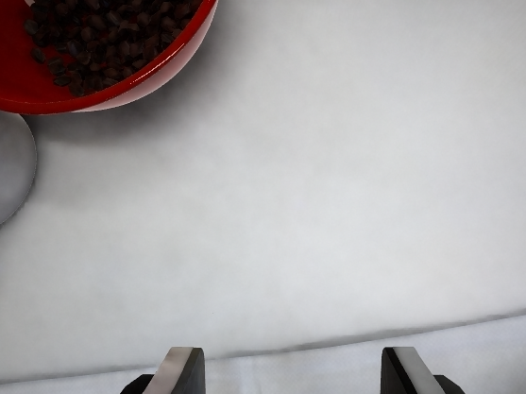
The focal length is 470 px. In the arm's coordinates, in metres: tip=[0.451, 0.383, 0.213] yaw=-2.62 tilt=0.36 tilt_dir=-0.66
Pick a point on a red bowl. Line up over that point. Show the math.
Red bowl: pixel (15, 87)
Going straight down, the gripper lands at: (325, 344)
Offset right in the image ≈ -0.156 m
Offset up in the image ≈ 0.129 m
Image right, in the arm's axes = (cos(yaw), sin(yaw)) = (cos(-2.62), sin(-2.62)) = (-0.867, -0.498)
Image up, in the arm's axes = (-sin(yaw), cos(yaw)) = (0.498, -0.867)
Move = offset right · image right + offset up · image up = -0.156 · (-0.867, -0.498) + 0.129 · (0.498, -0.867) = (0.199, -0.034) m
Goal = tip + move = (0.451, 0.383) + (0.199, -0.034) = (0.650, 0.349) m
Distance to move = √(0.199² + (-0.034)²) = 0.202 m
Lined up already (within 0.02 m)? 0.202 ≥ 0.02, so no
